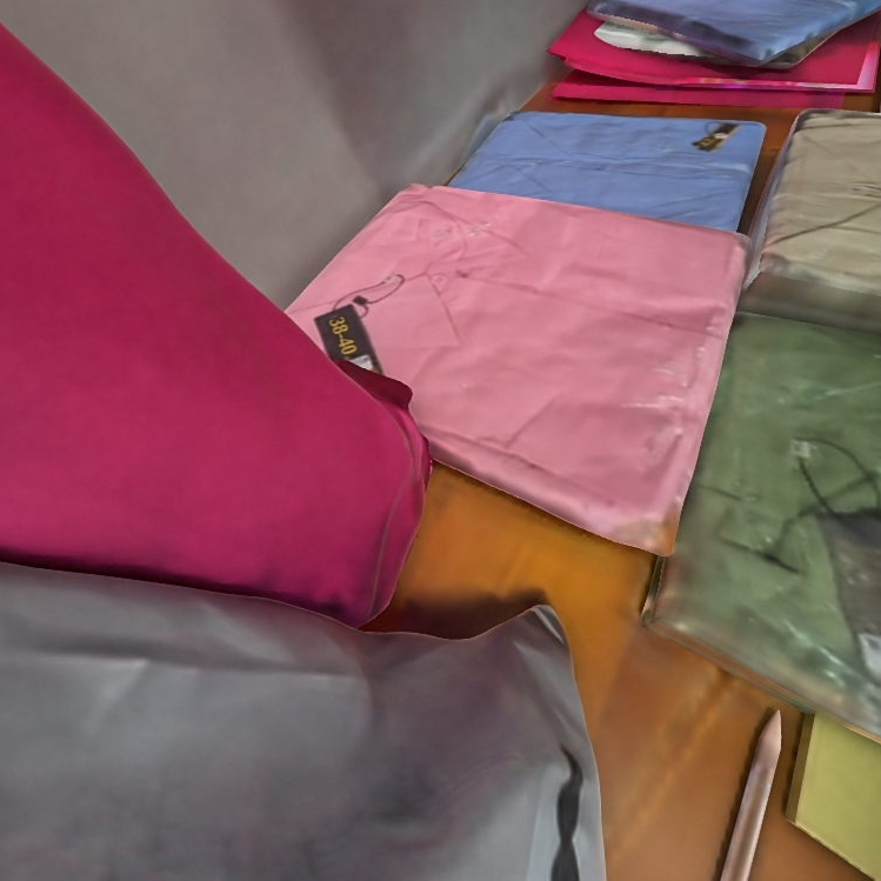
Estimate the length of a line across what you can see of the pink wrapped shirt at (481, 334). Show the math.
Real size ≈ 29.7 cm
Endpoints: (307, 287), (713, 398)
Apparent size = √((713 - 307)² + (398 - 287)²) = 421 px
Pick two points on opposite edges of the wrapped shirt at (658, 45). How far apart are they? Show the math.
Real size ≈ 20.2 cm
Endpoints: (596, 30), (738, 65)
Apparent size = √((738 - 596)² + (65 - 30)²) = 146 px
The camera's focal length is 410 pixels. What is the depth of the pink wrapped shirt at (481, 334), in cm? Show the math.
Depth = focal length · real size / apparent size = 410 · 29.7 / 421 = 28.9 cm
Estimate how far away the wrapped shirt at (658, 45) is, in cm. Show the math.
Depth = focal length · real size / apparent size = 410 · 20.2 / 146 = 56.7 cm
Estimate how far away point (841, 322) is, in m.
0.264
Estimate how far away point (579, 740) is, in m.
0.146
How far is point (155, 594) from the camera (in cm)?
8.8
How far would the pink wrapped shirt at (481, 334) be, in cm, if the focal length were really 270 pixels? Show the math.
Depth = focal length · real size / apparent size = 270 · 29.7 / 421 = 19.0 cm
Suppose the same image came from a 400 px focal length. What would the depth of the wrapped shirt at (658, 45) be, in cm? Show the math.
Depth = focal length · real size / apparent size = 400 · 20.2 / 146 = 55.3 cm
